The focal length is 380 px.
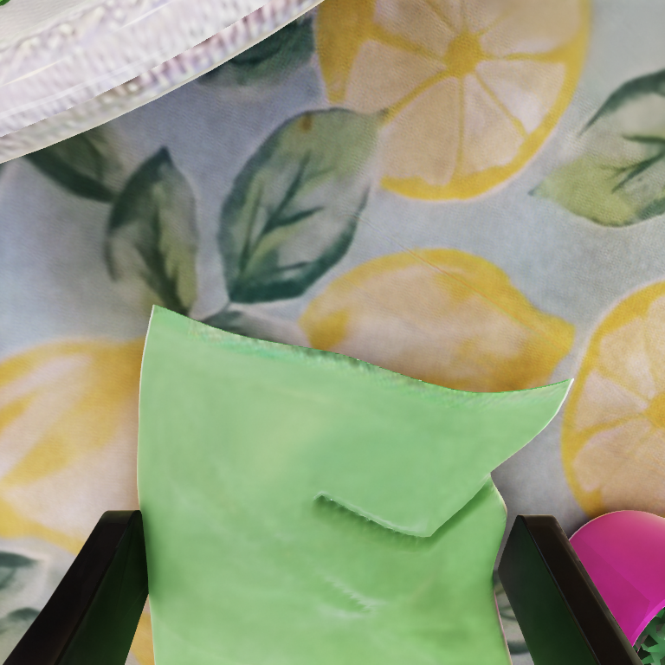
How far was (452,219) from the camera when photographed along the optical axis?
0.345ft

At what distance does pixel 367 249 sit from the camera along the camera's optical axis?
0.343 feet

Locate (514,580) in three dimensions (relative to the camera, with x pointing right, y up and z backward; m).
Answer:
(0.039, -0.053, -0.080)

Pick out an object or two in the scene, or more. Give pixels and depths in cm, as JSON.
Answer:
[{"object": "green squares", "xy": [319, 493], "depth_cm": 7.1}]

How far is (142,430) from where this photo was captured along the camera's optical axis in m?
0.079

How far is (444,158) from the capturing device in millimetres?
103

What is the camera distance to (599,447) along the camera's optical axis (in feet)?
0.374

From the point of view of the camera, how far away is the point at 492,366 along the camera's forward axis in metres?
0.110

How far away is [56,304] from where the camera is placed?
0.324 ft

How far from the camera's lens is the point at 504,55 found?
0.327 feet

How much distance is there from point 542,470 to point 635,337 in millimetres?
48

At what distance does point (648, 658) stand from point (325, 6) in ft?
0.597

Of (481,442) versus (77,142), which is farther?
(77,142)

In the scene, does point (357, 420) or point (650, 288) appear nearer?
point (357, 420)

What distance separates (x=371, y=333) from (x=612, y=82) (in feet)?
0.306

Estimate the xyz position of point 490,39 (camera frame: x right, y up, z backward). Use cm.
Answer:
(4.2, 7.8, -10.0)
